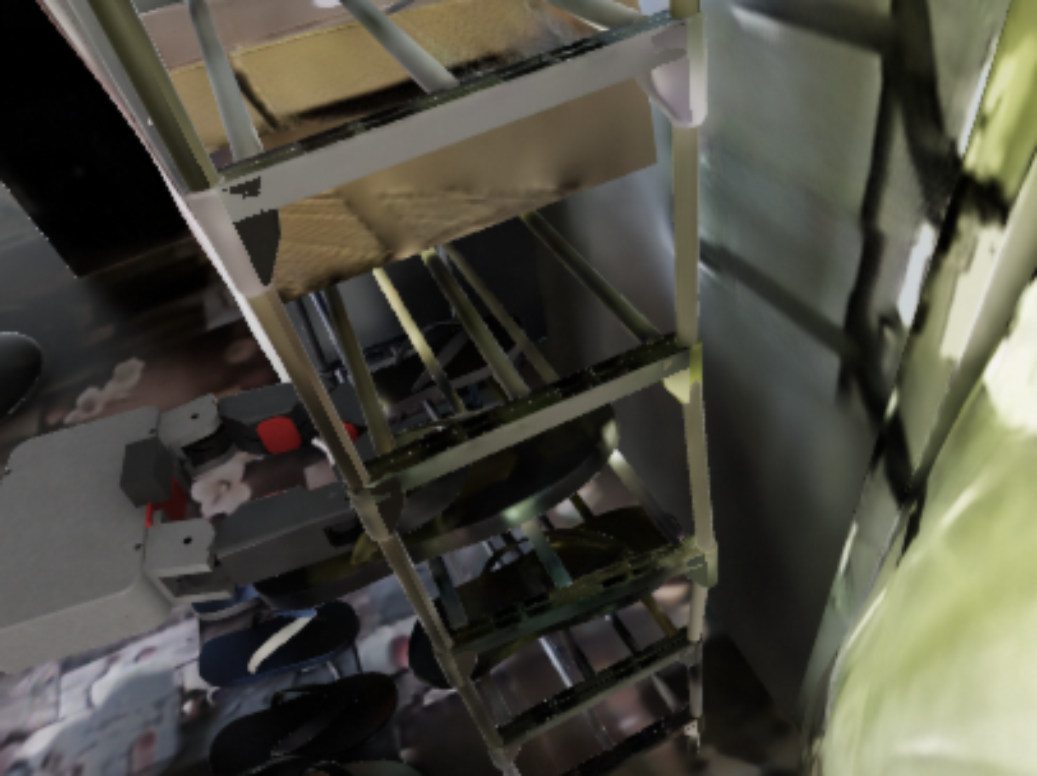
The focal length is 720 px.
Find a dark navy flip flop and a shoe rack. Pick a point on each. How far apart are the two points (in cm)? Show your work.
Dark navy flip flop: at (272, 647), depth ≈ 97.6 cm
Shoe rack: at (512, 90), depth ≈ 27.3 cm
Gap across the image ≈ 55.0 cm
Depth gap = 97.6 − 27.3 = 70.3 cm
Distance = √(gap across the image² + depth gap²) = √(55.0² + 70.3²) = 89.3 cm
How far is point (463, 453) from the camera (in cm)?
38.3
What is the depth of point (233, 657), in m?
1.023
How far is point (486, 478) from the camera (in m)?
0.512
